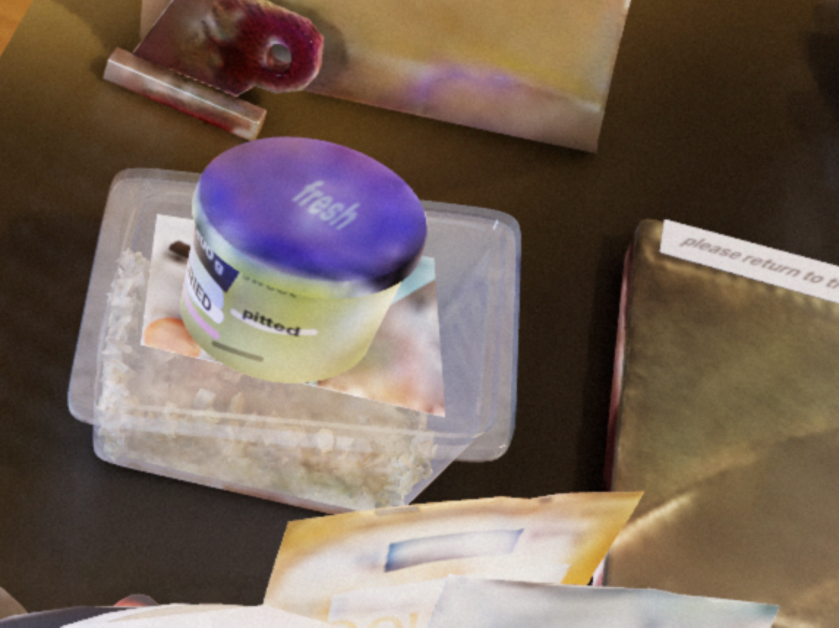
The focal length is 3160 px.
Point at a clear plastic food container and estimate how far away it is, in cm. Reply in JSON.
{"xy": [438, 334], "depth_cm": 133.2}
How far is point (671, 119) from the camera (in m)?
1.61
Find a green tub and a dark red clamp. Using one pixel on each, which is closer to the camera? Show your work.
Green tub: at (346, 199), depth ≈ 128.4 cm
Dark red clamp: at (167, 66), depth ≈ 150.9 cm
Comparison: 128.4 < 150.9
Closer: green tub
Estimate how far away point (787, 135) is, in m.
1.63
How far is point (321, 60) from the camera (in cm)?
149.5
